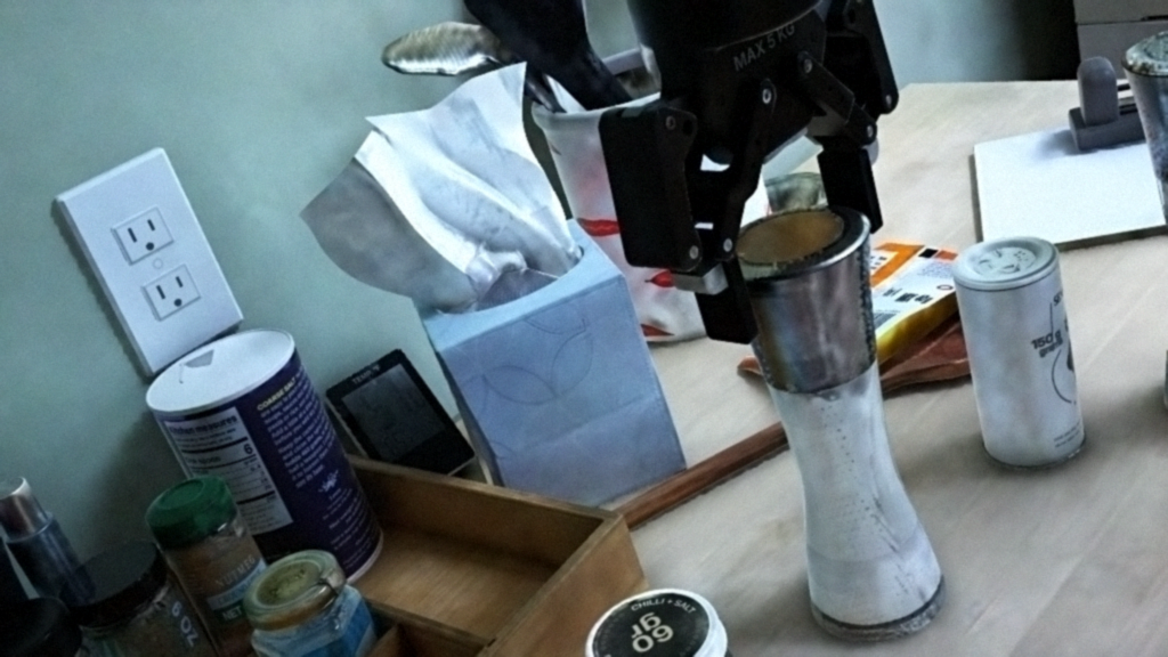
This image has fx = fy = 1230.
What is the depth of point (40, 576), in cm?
60.1
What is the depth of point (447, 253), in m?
0.675
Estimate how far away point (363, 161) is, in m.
0.634
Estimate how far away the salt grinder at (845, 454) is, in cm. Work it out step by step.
Actual size ≈ 19.9 cm
Endpoints: (794, 208), (885, 640)
Size in the image = √((885 − 794)² + (640 − 208)²) = 441 px
Depth = focal length × actual size ÷ size in the image = 1230 × 19.9 ÷ 441 = 55.5 cm
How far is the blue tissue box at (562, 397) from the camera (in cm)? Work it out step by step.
Actual size ≈ 14.3 cm
Endpoints: (511, 272), (606, 502)
Size in the image = √((606 − 511)² + (502 − 272)²) = 249 px
Depth = focal length × actual size ÷ size in the image = 1230 × 14.3 ÷ 249 = 70.6 cm
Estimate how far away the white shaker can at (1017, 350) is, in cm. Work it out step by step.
Actual size ≈ 12.0 cm
Endpoints: (1001, 237), (1036, 471)
Size in the image = √((1036 − 1001)² + (471 − 237)²) = 237 px
Depth = focal length × actual size ÷ size in the image = 1230 × 12.0 ÷ 237 = 62.3 cm
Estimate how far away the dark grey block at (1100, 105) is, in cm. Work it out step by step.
Actual size ≈ 6.8 cm
Endpoints: (1087, 59), (1111, 145)
Size in the image = √((1111 − 1087)² + (145 − 59)²) = 89 px
Depth = focal length × actual size ÷ size in the image = 1230 × 6.8 ÷ 89 = 94.0 cm
